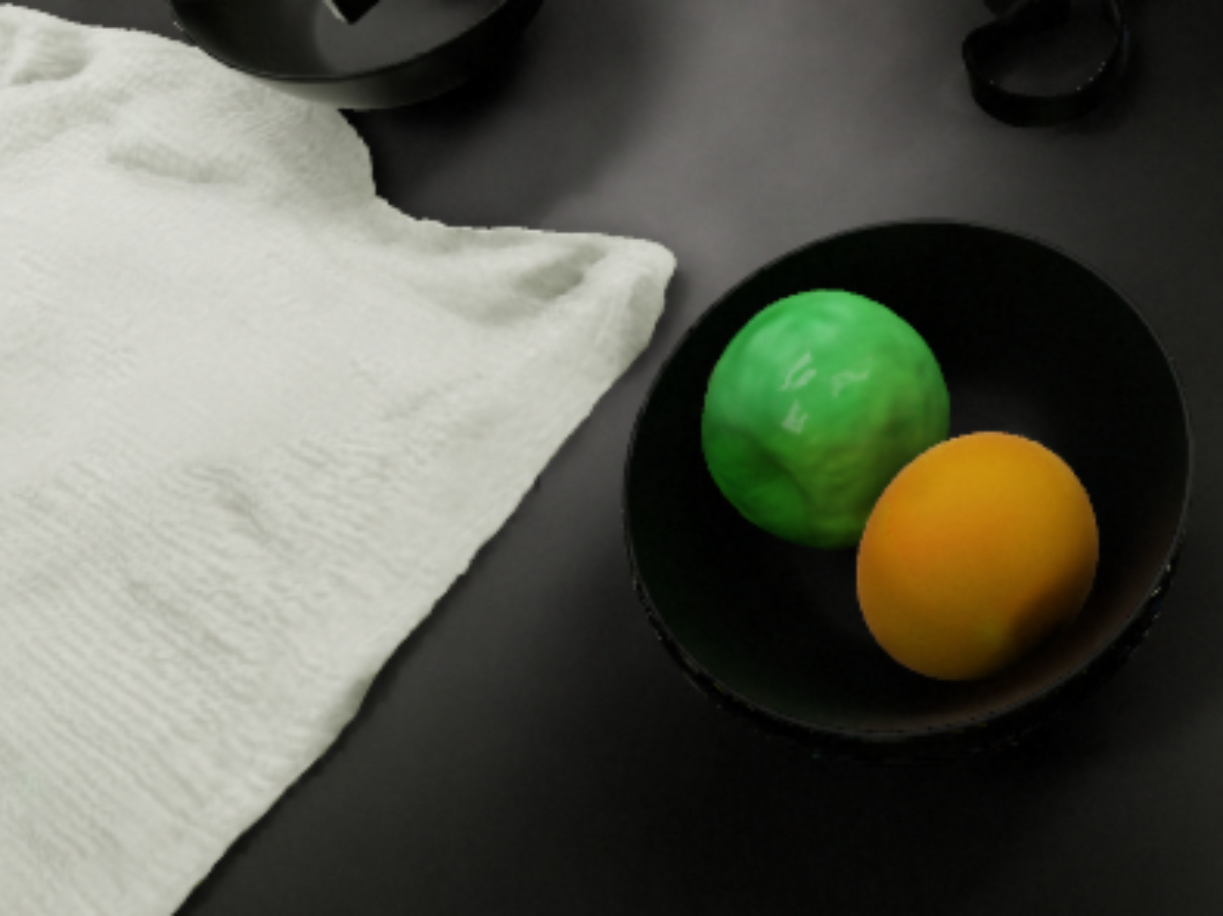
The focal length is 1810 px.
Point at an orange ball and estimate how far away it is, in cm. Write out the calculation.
Position in the image: (938, 541)
Endpoints: (977, 432), (977, 680)
Size in pixels = 680 - 432 = 248 px
True size ~ 7.0 cm
Depth = focal length * true size / size in pixels = 1810 * 7.0 / 248 = 51.1 cm
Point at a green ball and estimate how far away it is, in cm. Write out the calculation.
Position in the image: (808, 476)
Endpoints: (738, 511), (898, 317)
Size in pixels = sqrt((898 - 738)**2 + (511 - 317)**2) = 251 px
True size ~ 7.8 cm
Depth = focal length * true size / size in pixels = 1810 * 7.8 / 251 = 56.2 cm
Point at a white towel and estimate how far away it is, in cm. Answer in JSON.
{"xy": [231, 461], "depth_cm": 66.1}
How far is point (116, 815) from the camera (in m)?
0.59
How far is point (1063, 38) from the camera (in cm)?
71.9
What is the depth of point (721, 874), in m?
0.56
